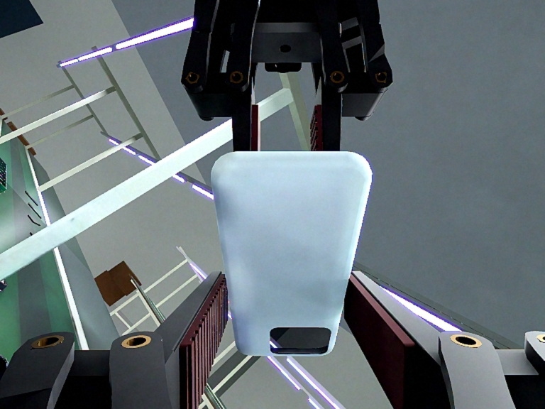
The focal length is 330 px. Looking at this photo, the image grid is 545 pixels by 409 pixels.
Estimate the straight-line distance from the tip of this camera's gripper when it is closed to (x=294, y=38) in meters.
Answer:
0.123

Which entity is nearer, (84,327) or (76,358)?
(76,358)

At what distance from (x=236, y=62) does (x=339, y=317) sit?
0.130 meters

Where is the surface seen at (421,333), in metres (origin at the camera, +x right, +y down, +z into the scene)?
(0.040, 0.034, 0.087)

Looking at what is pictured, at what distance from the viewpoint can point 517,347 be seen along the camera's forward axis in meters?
0.954

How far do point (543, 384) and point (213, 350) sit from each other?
0.091m

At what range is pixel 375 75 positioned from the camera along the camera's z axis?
0.146 meters

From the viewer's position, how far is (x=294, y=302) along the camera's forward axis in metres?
0.152

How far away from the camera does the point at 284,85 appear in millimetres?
1085

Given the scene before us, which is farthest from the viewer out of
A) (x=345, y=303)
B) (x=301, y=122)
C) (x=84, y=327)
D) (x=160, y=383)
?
(x=84, y=327)

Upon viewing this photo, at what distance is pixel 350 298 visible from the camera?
140 mm

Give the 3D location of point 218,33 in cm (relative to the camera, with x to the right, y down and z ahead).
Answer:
(-2.9, -9.1, 17.5)

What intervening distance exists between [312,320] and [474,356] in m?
0.101

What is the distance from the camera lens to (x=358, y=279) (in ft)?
0.455

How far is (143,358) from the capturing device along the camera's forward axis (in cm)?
6.5

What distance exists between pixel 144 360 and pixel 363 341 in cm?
8.2

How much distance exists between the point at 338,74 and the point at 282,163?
0.067m

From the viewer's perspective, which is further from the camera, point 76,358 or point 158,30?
point 158,30

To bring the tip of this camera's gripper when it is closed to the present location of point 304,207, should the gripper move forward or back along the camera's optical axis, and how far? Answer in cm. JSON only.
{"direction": "back", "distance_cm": 3.8}

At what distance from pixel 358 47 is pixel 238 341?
6.78 inches

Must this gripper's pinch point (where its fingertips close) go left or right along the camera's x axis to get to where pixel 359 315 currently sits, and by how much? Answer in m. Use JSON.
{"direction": "right", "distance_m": 0.027}

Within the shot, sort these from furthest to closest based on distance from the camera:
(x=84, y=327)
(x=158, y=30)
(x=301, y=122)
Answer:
(x=158, y=30) > (x=84, y=327) > (x=301, y=122)

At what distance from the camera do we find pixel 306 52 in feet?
0.556

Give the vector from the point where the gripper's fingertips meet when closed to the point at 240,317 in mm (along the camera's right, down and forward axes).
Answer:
(-22, 12, 6)

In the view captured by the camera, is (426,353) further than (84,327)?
No

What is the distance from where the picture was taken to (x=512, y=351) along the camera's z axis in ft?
0.252

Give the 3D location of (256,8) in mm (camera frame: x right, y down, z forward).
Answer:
(-7, -91, 153)
